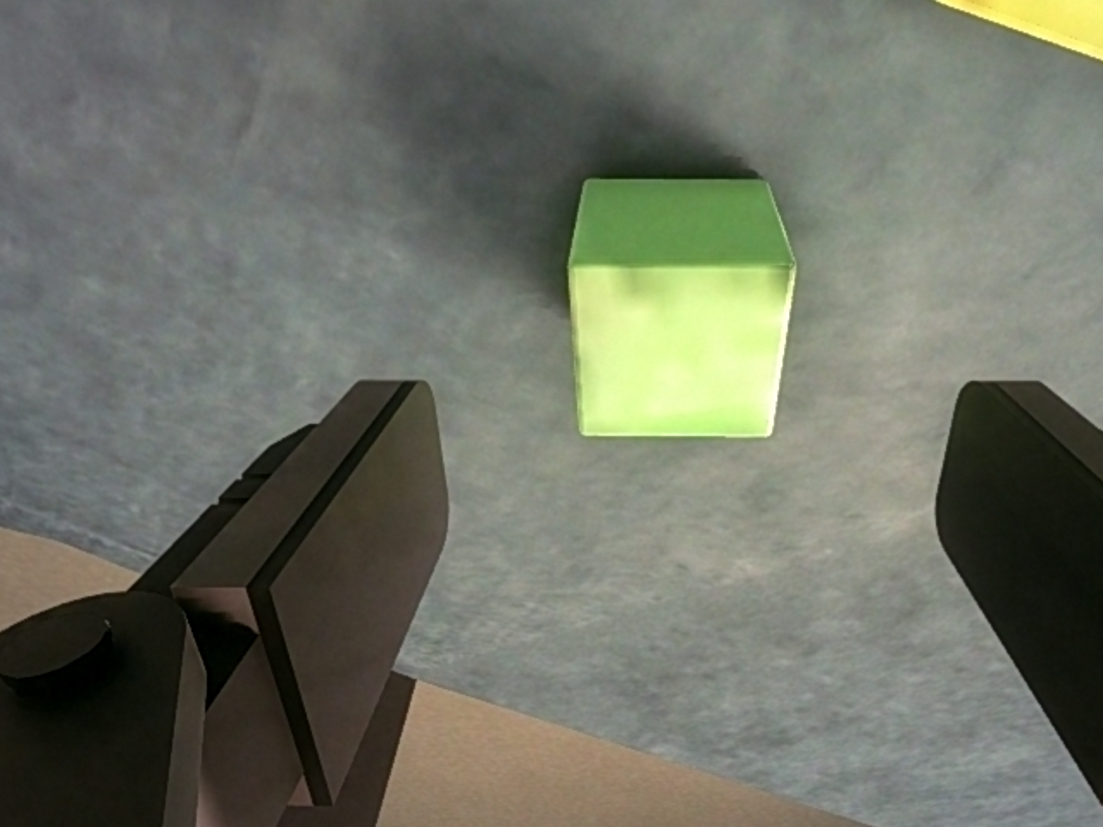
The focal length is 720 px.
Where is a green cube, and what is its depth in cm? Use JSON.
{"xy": [659, 248], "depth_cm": 11.2}
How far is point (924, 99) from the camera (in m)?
0.128
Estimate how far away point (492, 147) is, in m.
0.133
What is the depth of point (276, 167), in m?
0.136
